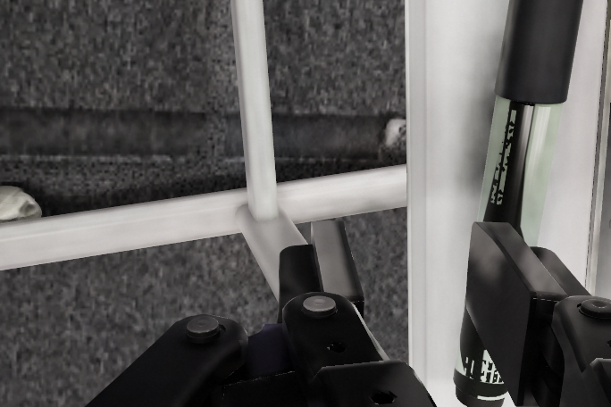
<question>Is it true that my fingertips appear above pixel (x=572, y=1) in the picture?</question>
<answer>No</answer>
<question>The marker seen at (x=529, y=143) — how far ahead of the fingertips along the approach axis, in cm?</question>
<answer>Approx. 4.3 cm</answer>
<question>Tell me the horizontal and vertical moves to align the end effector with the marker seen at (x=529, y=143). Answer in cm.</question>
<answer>Right by 3.9 cm, then up by 1.4 cm</answer>
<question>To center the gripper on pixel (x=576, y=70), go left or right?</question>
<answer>Right</answer>
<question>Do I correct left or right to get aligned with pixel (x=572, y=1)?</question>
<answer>Right</answer>
